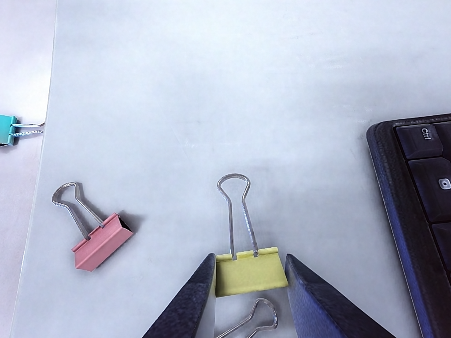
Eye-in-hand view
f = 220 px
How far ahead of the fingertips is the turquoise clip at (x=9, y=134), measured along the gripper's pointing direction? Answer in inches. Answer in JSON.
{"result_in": 4.6}

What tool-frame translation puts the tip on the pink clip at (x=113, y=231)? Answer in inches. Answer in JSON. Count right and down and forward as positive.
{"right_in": -2.5, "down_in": -0.1, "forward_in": 0.9}

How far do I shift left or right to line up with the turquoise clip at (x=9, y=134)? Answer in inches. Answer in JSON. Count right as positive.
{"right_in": -7.6}

